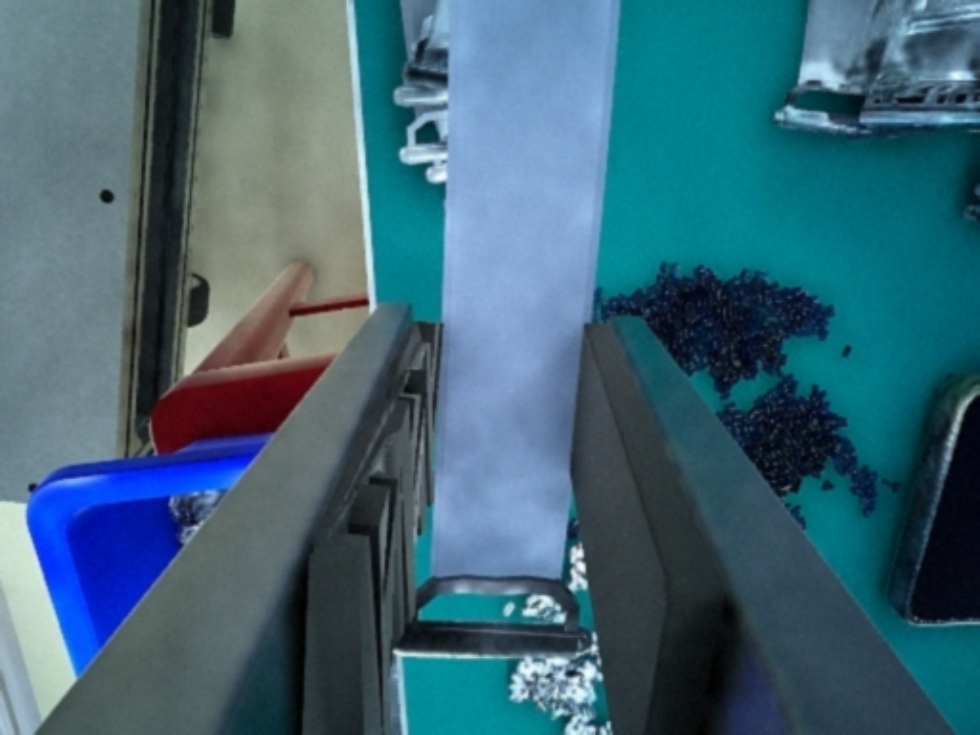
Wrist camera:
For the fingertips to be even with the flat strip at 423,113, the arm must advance 0.091 metres.
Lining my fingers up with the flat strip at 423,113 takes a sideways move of 0.019 metres left.
